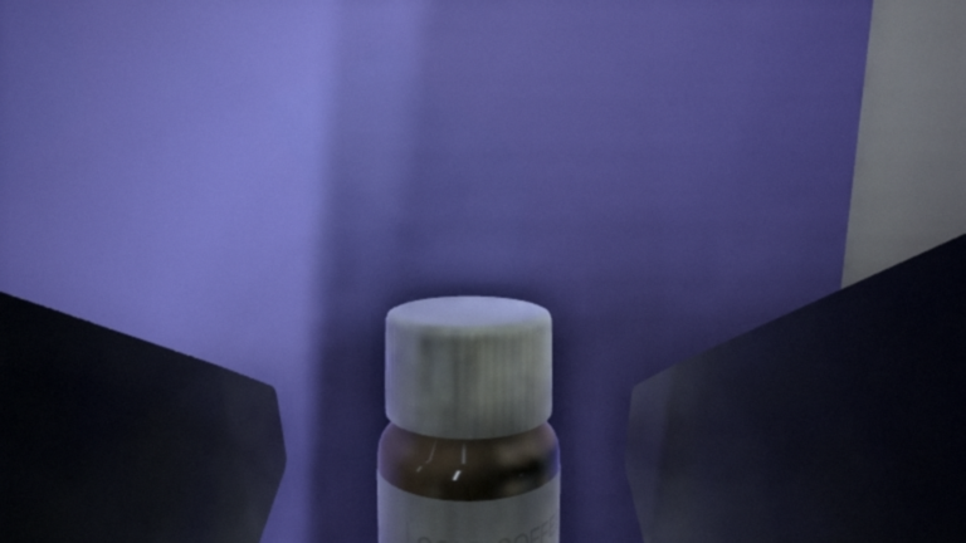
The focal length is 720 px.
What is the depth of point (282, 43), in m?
0.098
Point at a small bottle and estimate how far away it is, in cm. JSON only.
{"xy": [467, 468], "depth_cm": 8.3}
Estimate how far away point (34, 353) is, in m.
0.040
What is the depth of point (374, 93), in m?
0.099
